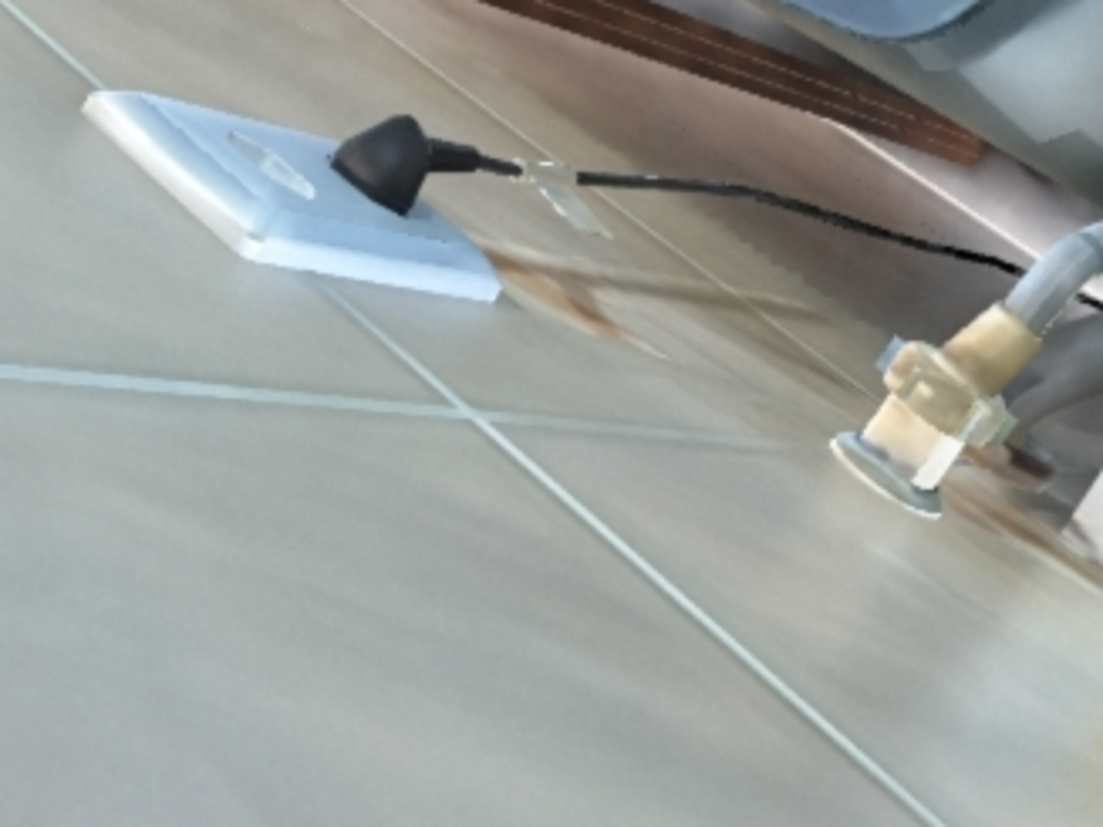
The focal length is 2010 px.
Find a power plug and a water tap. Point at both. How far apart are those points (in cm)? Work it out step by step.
Power plug: pixel (392, 163), depth ≈ 61.7 cm
Water tap: pixel (942, 396), depth ≈ 67.2 cm
Offset in the image plane ≈ 19.7 cm
Depth offset = 67.2 - 61.7 = 5.5 cm
Distance = sqrt(offset in the image plane^2 + depth offset^2) = sqrt(19.7^2 + 5.5^2) = 20.5 cm
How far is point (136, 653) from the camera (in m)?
0.32
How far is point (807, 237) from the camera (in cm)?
112.3
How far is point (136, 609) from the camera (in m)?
0.33
